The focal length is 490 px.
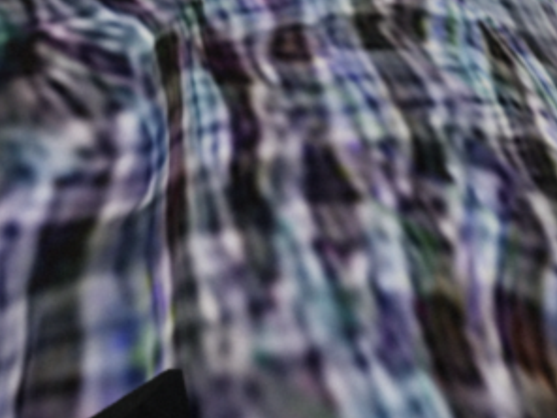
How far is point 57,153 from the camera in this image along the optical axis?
16.9cm

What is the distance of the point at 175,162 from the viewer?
16.3 cm

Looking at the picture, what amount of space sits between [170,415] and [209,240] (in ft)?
0.18

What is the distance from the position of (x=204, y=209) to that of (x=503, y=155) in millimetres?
93

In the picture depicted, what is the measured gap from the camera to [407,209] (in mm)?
141

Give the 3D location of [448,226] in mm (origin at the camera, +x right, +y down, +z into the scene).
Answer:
(49, 5, 134)

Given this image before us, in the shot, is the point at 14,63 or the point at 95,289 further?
the point at 14,63

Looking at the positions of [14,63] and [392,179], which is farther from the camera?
[14,63]

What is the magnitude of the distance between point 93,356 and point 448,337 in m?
0.09

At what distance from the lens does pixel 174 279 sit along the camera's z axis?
0.14m

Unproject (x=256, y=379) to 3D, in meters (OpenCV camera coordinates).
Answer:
(-0.004, 0.042, 0.126)

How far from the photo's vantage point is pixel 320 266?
138 mm

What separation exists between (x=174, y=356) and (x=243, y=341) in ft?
0.06

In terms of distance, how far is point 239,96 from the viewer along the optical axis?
0.18 metres

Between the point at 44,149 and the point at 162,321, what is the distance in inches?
2.82

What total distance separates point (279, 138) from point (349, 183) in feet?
0.10

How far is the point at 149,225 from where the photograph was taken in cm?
15.0

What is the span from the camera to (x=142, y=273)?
0.14 metres

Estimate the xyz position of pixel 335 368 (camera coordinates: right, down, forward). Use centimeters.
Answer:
(1.5, 3.9, 12.1)

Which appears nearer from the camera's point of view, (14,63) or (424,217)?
(424,217)

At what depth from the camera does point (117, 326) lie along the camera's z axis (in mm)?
136
